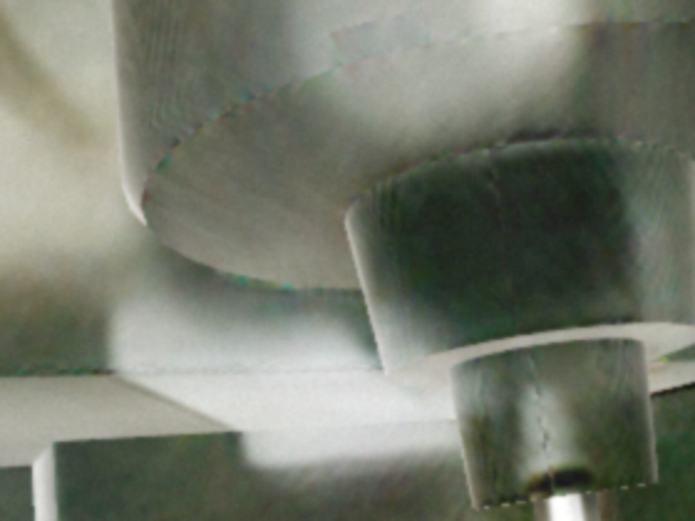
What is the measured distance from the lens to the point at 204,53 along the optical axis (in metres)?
0.164

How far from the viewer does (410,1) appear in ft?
0.473

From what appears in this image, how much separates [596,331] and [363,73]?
0.218ft

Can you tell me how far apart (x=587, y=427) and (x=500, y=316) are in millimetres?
30

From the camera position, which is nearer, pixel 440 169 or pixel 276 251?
pixel 440 169

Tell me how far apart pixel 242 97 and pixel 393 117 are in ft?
0.081

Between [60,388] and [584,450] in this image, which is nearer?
[584,450]

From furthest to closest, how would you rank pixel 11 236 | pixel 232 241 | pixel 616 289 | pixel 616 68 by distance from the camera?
1. pixel 11 236
2. pixel 232 241
3. pixel 616 289
4. pixel 616 68

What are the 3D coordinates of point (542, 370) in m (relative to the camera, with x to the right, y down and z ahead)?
(0.038, 0.021, 0.187)

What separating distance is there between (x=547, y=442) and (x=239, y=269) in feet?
0.328

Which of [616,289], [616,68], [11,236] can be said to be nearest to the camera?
[616,68]

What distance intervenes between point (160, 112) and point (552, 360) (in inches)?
3.28

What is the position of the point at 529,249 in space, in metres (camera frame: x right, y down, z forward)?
(0.033, -0.002, 0.177)

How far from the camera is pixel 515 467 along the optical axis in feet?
0.612

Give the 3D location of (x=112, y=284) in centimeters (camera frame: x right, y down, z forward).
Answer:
(-5.9, 0.7, 26.9)

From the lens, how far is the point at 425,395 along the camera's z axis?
0.361 metres

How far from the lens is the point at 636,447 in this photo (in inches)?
7.36

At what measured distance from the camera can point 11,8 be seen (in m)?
0.281

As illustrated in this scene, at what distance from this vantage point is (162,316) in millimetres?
271

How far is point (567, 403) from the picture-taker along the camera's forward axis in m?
0.185

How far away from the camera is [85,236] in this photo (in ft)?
0.886

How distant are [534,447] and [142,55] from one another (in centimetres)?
10.0

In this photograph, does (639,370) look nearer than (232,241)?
Yes
